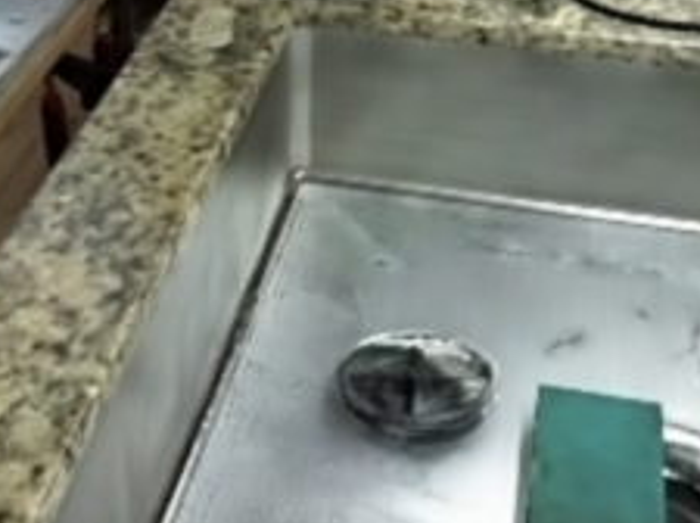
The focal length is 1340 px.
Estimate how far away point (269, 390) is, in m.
0.835
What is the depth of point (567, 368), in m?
0.860
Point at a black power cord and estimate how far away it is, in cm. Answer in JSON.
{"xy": [695, 26], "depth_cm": 91.5}
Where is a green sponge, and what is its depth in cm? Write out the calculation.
Pixel: (570, 474)
Endpoints: (528, 486), (665, 497)
Apparent size = √((665 - 528)² + (497 - 486)²) = 137 px
Real size ≈ 7.3 cm
Depth = focal length · real size / apparent size = 1340 · 7.3 / 137 = 71.4 cm
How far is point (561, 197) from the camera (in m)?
0.995
